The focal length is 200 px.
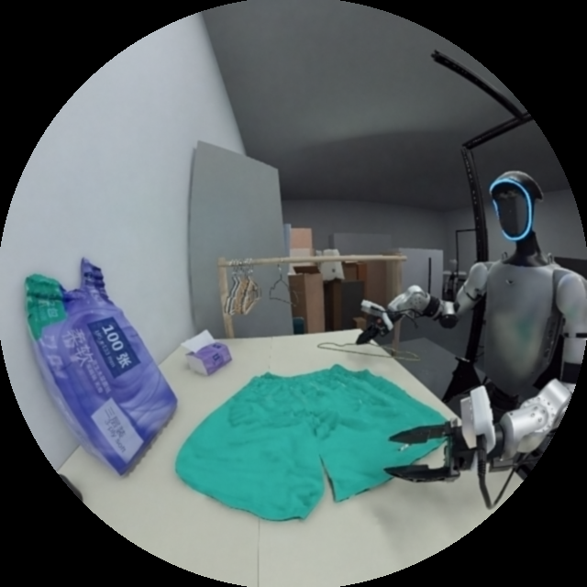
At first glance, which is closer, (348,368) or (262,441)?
(262,441)

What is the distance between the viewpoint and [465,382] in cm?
70.8

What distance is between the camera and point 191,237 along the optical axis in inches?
33.91

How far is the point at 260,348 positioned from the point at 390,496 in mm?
631

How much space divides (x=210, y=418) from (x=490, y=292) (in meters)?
0.669

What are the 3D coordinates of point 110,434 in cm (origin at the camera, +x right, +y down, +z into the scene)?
(-27.8, 21.4, 16.6)

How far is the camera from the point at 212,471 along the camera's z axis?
215 mm

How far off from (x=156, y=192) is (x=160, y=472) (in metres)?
0.820

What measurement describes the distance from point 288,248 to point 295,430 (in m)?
1.482

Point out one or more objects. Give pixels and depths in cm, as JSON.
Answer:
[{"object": "large purple package", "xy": [84, 371], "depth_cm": 18.3}, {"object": "small purple tissue pack", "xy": [206, 350], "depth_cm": 56.6}, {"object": "green shorts", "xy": [270, 474], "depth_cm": 22.6}, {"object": "wooden clothes rack", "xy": [224, 284], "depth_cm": 81.8}]

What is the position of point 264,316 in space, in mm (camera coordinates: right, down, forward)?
(-184, 149, 1288)

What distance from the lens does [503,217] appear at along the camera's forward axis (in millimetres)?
245

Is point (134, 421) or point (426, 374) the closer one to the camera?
point (134, 421)

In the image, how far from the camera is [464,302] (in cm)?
43.7

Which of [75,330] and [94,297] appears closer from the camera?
[75,330]

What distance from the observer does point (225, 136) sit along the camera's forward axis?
136.3 cm

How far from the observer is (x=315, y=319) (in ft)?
6.117

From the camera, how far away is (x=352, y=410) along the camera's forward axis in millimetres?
373
